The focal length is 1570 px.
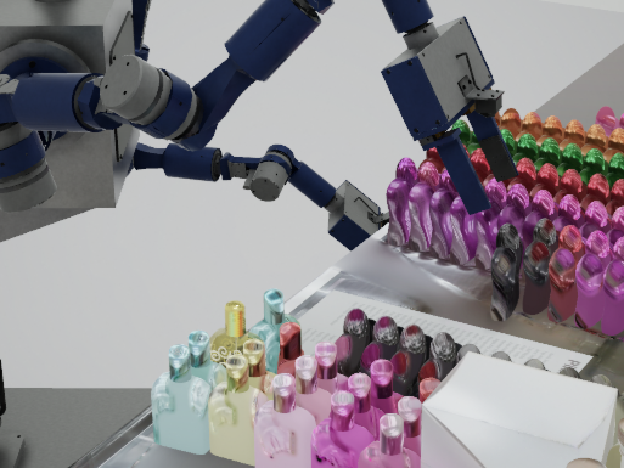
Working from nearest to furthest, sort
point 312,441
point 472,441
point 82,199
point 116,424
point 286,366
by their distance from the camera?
1. point 472,441
2. point 312,441
3. point 286,366
4. point 82,199
5. point 116,424

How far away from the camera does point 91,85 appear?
170.4 cm

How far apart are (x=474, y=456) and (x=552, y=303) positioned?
0.470 m

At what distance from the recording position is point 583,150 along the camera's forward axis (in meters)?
2.079

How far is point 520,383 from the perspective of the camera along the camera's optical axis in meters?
1.414

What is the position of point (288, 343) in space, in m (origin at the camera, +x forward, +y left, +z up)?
(1.581, 0.023, -0.110)

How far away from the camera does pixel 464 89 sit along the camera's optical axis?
5.467 ft

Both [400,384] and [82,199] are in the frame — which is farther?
[82,199]

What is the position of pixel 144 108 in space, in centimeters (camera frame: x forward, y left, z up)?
(161.8, 17.3, 12.9)

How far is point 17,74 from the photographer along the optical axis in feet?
6.735

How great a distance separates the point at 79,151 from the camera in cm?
214.9

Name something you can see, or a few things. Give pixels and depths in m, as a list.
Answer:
- pink bottle (275, 435): 1.506 m
- black bottle (505, 258): 1.788 m
- teal bottle (172, 394): 1.555 m

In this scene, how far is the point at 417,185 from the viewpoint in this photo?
1969mm

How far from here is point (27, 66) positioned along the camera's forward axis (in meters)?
2.048

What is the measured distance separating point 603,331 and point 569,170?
24.7 centimetres

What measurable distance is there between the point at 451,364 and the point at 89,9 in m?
0.842

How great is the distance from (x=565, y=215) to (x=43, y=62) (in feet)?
2.311

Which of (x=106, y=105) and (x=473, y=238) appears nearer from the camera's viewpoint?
(x=106, y=105)
